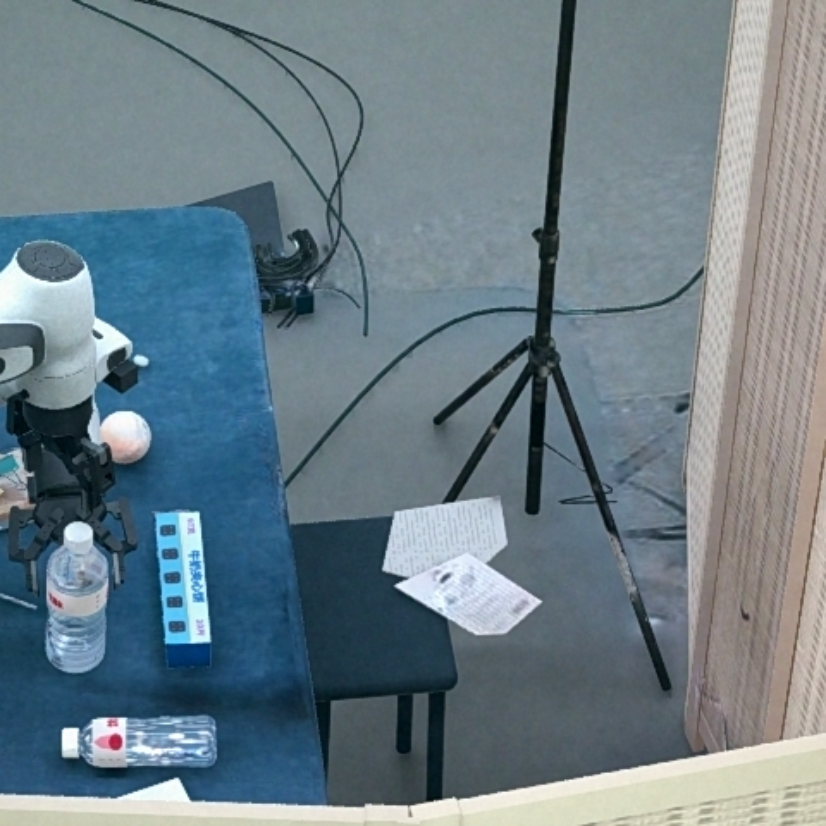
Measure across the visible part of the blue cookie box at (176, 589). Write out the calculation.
Physical size ≈ 5.3 cm
Endpoints: (160, 591), (206, 586)
Size in the image = √((206 − 160)² + (591 − 586)²) = 46 px
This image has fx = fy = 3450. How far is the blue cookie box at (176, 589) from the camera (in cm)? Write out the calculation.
Distance from the camera = focal length × physical size / size in the image = 3450 × 5.3 / 46 = 397.5 cm
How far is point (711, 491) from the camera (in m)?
4.577
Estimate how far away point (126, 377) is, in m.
3.692
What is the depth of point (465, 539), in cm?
449.3
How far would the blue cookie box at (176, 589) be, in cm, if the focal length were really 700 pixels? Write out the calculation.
Distance from the camera = focal length × physical size / size in the image = 700 × 5.3 / 46 = 80.7 cm
